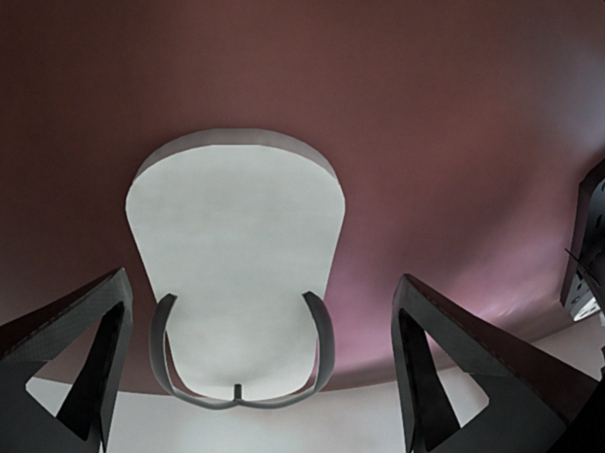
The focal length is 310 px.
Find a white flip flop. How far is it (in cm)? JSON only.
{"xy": [198, 220], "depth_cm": 10.4}
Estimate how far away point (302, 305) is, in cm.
14.4
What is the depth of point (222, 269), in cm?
12.3
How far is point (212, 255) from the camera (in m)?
0.117
